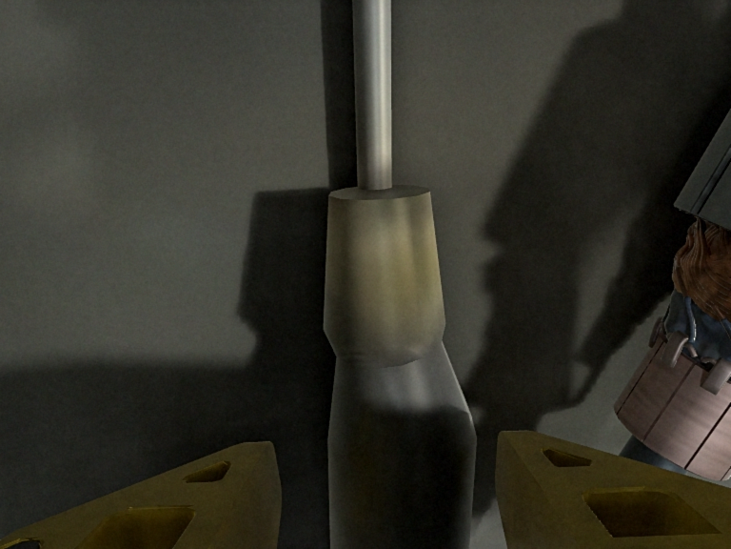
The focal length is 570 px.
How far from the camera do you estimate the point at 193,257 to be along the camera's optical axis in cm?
9.5

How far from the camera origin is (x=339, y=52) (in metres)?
0.086

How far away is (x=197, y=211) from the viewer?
9.2cm

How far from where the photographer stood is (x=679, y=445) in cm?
8.9

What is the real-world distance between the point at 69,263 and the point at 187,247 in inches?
0.74

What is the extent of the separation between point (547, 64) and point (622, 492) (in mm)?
64

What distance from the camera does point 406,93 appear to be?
0.090 meters

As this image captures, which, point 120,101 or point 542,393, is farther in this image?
point 542,393

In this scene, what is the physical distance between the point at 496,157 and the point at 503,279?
0.074 feet

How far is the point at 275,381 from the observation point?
106 millimetres

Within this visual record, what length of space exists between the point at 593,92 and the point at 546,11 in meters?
0.015

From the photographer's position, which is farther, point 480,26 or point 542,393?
point 542,393

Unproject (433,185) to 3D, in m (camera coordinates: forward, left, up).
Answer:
(0.096, -0.011, 0.015)

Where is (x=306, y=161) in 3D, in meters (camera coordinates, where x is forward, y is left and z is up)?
(0.092, 0.010, 0.018)

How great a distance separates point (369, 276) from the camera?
0.266ft

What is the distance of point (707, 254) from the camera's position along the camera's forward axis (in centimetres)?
8.8
